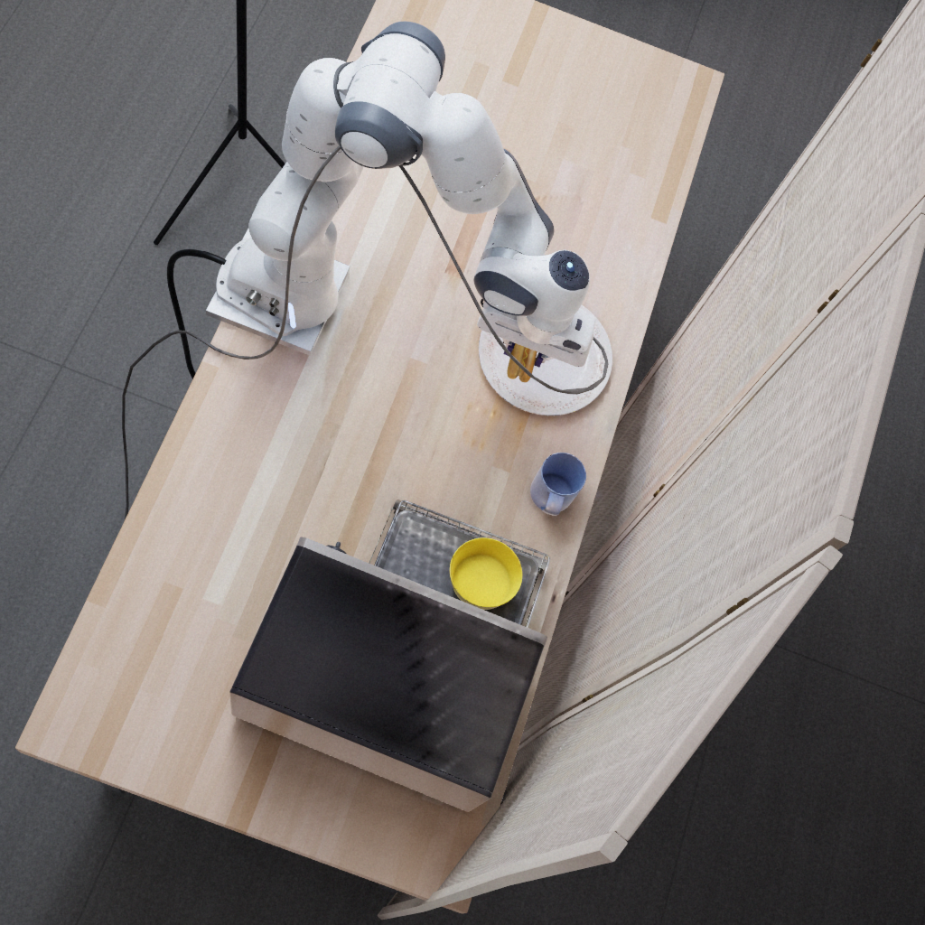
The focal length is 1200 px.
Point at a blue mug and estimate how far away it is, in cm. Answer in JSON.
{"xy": [557, 482], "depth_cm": 220.5}
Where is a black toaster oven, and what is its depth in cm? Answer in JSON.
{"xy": [398, 649], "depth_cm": 181.7}
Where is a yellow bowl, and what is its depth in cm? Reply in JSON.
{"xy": [496, 579], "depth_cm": 199.2}
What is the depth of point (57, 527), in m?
2.815
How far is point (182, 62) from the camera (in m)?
3.357
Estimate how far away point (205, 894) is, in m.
2.575
